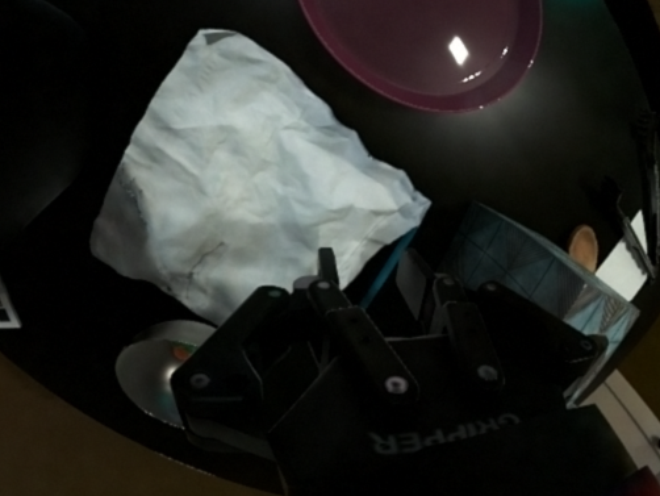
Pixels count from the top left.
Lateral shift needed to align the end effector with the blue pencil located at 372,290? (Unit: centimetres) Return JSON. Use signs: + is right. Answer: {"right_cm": 3}
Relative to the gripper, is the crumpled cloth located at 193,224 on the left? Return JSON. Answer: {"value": true}
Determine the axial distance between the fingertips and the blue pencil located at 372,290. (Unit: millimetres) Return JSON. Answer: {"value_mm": 72}
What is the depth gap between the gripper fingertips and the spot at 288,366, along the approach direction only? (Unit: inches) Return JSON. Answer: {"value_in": 3}
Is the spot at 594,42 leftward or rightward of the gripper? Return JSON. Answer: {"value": "right"}
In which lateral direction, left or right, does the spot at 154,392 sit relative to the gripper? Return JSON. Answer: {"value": "left"}
